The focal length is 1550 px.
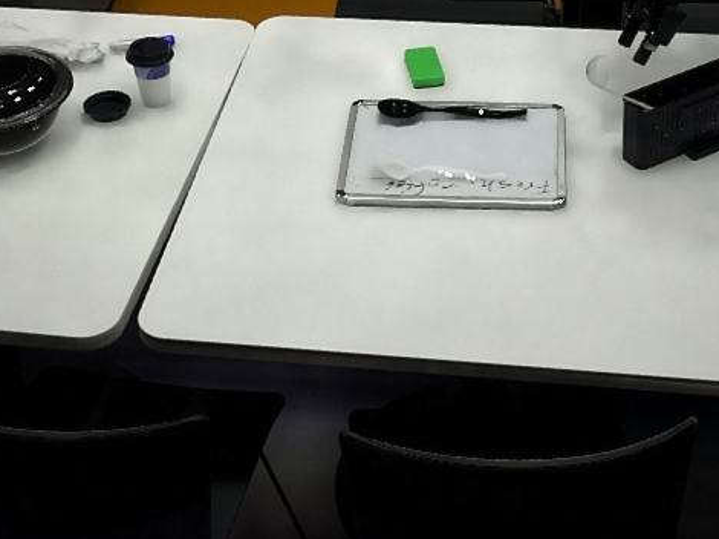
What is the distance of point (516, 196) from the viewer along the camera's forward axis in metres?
2.39

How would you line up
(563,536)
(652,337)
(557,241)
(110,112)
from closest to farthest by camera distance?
(563,536) → (652,337) → (557,241) → (110,112)

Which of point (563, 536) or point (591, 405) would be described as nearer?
point (563, 536)

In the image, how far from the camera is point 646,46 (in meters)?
2.31

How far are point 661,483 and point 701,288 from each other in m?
0.36

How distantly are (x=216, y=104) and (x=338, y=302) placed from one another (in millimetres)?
579

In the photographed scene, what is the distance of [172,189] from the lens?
2.46 metres

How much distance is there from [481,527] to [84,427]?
754 millimetres

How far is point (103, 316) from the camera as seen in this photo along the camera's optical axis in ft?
7.28

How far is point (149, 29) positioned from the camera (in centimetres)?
286.8

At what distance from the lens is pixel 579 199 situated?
7.866 ft

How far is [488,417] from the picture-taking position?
244.2 cm

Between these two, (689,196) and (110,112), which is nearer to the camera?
(689,196)

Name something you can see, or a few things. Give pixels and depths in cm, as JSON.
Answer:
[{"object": "black utensil holder", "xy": [681, 106], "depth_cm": 241.4}, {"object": "chair", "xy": [136, 467], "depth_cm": 200.5}, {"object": "clear spoon", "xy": [392, 169], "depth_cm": 245.2}]

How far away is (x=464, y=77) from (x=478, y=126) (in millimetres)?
172

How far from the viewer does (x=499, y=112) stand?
2557mm

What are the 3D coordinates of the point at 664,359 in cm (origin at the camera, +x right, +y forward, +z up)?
(41.5, 210.9, -12.1)

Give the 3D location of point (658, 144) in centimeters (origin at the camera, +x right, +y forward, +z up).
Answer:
(47.1, 243.2, 19.6)
